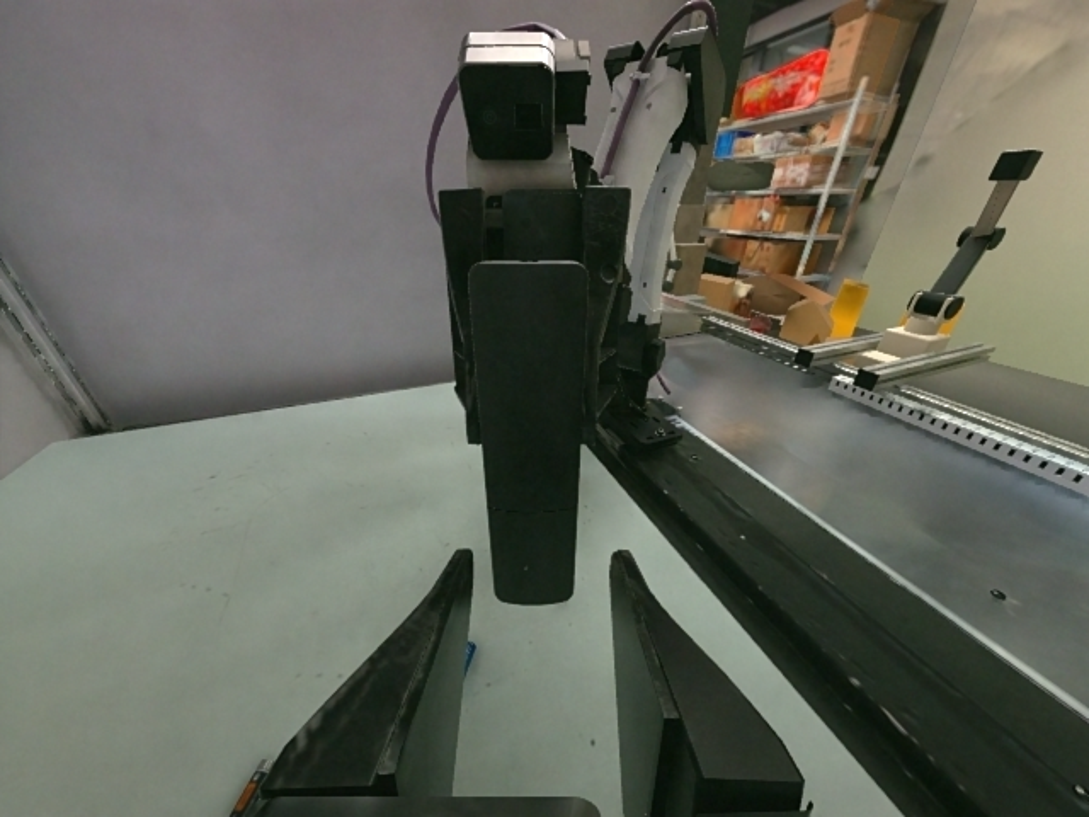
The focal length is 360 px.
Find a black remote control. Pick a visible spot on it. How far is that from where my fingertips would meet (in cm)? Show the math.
Where the fingertips would meet: pixel (541, 584), depth ≈ 14.3 cm
Black remote control: pixel (519, 331), depth ≈ 11.7 cm
Ahead = object depth - fingertip depth = 11.7 - 14.3 = -2.6 cm
Right of the fingertips ≈ -0.7 cm
Down from the fingertips ≈ -9.4 cm
Straight-line distance = sqrt(ahead^2 + right^2 + down^2) = sqrt((-2.6)^2 + (-0.7)^2 + (-9.4)^2) = 9.8 cm
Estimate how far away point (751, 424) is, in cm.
57.2
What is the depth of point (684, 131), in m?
0.382
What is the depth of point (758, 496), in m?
0.426
